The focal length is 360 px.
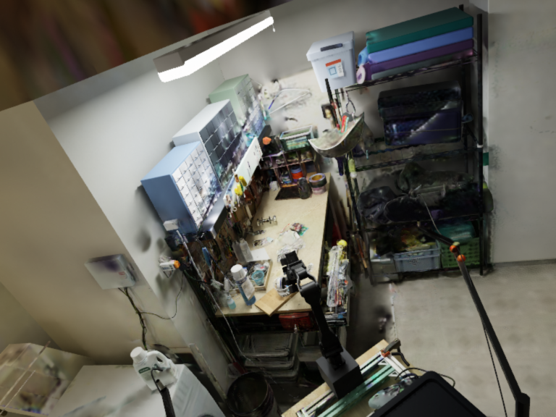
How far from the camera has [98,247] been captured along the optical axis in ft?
5.284

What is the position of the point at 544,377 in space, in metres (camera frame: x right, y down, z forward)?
(1.577, 1.002, 2.153)

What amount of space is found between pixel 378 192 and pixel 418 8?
1285mm

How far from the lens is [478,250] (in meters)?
2.804

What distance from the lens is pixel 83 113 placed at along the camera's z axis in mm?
1473

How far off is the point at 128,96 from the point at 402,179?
1938 mm

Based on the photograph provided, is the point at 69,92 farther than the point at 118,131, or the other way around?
the point at 118,131

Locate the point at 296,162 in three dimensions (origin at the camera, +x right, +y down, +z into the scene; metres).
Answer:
(0.154, -0.384, 3.029)

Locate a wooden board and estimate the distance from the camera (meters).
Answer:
(271, 298), 2.044 meters

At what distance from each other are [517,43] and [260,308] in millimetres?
2060

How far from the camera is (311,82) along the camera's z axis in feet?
9.226

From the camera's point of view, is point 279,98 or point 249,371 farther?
point 279,98

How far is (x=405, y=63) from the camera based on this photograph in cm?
209.7

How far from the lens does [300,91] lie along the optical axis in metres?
2.863

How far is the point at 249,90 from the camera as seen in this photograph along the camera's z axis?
8.969 ft

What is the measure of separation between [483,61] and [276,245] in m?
1.731

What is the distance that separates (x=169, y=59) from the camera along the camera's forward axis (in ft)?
3.743

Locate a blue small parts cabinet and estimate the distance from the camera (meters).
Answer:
(186, 194), 1.714 meters

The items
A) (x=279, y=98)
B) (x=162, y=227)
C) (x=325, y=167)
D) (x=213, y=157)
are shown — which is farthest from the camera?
(x=325, y=167)
